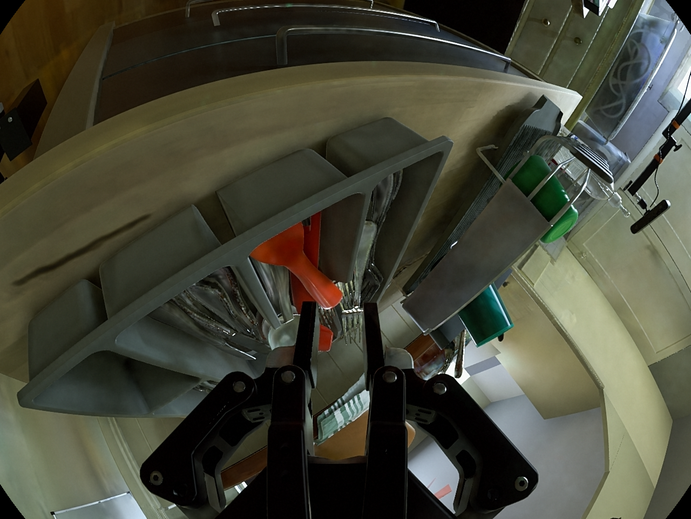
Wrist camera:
**Question:** Forward gap along the gripper's axis between gripper tips and the dish rack at (488, 244)?
**Answer:** Around 15.8 cm.

**Question:** Forward gap along the gripper's axis between gripper tips and the spot at (233, 204)?
**Answer:** Around 0.7 cm.

**Question:** Forward gap along the gripper's axis between gripper tips and the spot at (366, 46)?
**Answer:** Around 29.1 cm.

**Question:** Forward gap along the gripper's axis between gripper tips and the spot at (315, 187)?
**Answer:** Around 1.4 cm.

**Question:** How far to the left or right of where the gripper is pointing is the dish rack at (488, 244)?
**Answer:** 16.9 cm to the right.

